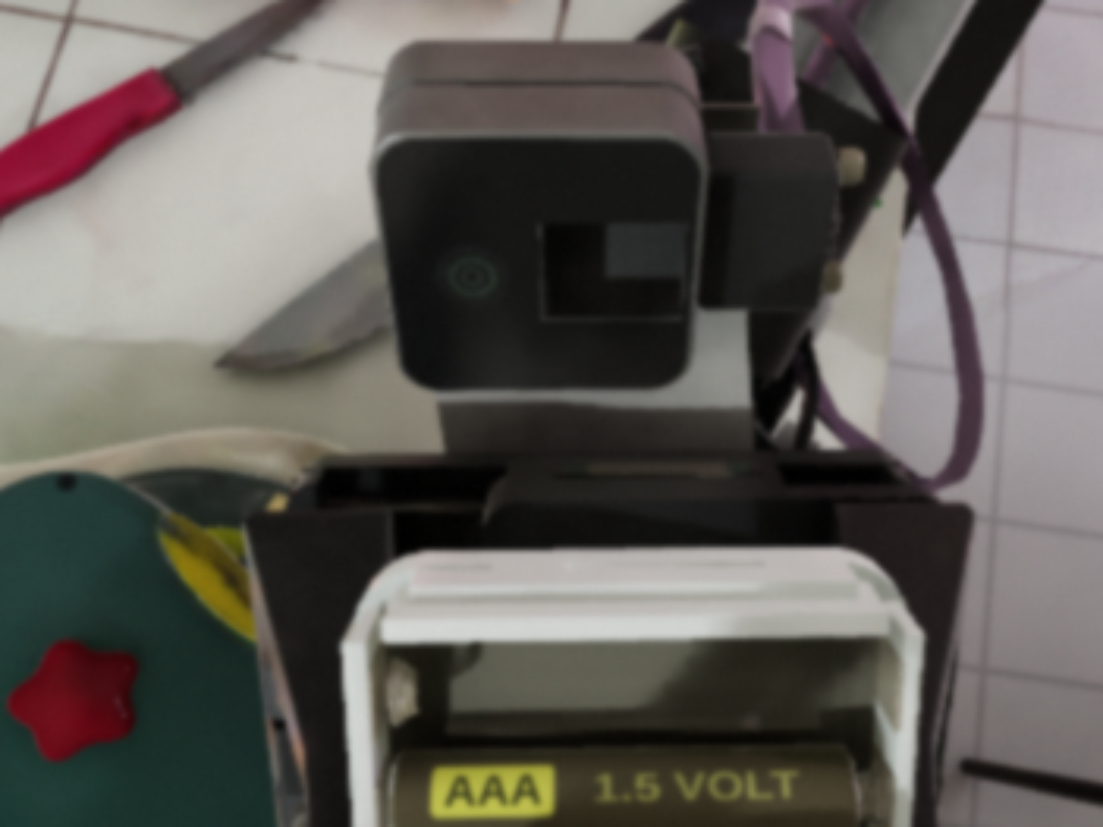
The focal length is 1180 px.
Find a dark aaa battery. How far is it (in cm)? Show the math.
Location: (670, 819)
Edge pixels: (383, 808), (857, 801)
Size in the image = sqrt((857 - 383)^2 + (808 - 801)^2) = 474 px
Real size: about 4.3 cm
Depth = focal length * real size / size in the image = 1180 * 4.3 / 474 = 10.7 cm
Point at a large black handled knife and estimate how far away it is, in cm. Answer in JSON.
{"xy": [359, 300], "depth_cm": 46.7}
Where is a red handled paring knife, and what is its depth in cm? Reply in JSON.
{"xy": [32, 171], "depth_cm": 47.2}
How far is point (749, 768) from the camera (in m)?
0.109
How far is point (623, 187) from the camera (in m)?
0.144
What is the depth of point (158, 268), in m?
0.477
